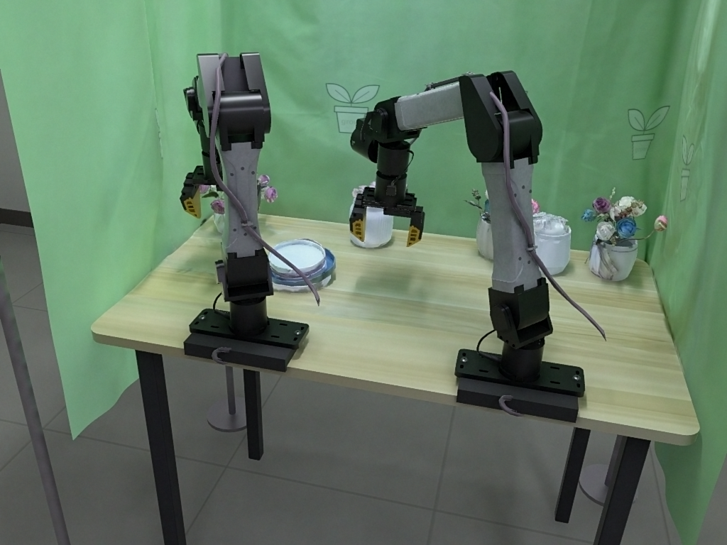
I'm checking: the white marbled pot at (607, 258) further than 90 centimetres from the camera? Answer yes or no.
Yes.
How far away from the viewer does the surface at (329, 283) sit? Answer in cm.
135 centimetres.
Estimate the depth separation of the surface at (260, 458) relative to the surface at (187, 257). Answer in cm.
50 centimetres.
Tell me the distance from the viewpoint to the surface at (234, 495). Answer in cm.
181 centimetres.
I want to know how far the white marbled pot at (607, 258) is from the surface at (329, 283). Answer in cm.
58 centimetres.
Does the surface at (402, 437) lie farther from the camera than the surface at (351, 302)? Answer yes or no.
Yes.
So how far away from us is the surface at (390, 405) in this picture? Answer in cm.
217 centimetres.
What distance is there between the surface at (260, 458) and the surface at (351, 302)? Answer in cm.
86 centimetres.
